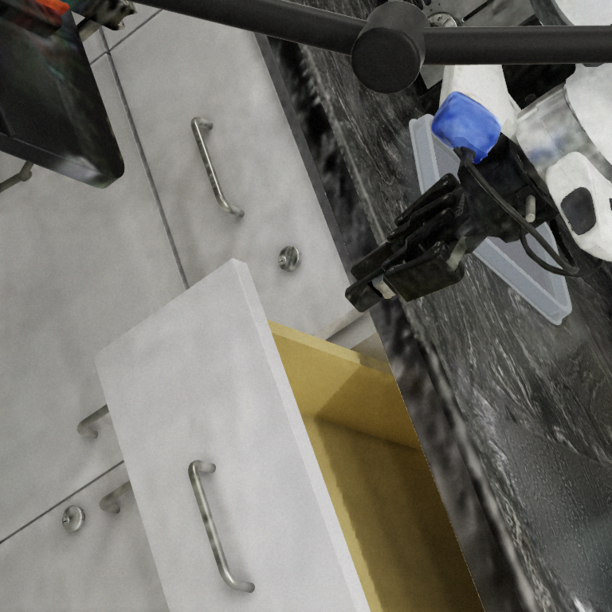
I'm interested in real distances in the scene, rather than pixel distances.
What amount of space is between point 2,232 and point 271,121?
0.336 m

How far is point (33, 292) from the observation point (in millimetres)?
1876

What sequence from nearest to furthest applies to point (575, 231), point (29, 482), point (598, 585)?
point (575, 231) < point (598, 585) < point (29, 482)

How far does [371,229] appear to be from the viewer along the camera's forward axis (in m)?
1.643

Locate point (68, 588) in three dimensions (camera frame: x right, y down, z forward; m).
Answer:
(-0.219, 0.260, 1.762)

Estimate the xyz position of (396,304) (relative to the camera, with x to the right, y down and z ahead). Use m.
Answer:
(0.076, -0.002, 1.610)

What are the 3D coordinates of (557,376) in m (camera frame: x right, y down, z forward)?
(0.234, 0.066, 1.785)

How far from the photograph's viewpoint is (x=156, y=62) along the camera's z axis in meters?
1.852

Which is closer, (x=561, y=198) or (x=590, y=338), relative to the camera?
(x=561, y=198)

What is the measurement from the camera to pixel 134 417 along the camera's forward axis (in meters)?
1.526

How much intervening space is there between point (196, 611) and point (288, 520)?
0.105 m

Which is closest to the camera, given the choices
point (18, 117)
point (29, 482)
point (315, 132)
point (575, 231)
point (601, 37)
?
point (601, 37)

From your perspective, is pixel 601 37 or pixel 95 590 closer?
pixel 601 37

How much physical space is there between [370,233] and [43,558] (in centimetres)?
44.8

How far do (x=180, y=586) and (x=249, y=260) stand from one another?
37.2cm

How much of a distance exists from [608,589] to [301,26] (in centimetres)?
69.9

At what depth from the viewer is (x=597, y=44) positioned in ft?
3.622

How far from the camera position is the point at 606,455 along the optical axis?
69.96 inches

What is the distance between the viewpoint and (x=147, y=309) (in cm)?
178.4

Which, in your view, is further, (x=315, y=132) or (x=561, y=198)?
(x=315, y=132)

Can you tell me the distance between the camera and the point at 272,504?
4.681 feet

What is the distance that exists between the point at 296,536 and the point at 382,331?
26.3cm

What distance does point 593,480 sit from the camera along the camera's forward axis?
171.5 cm
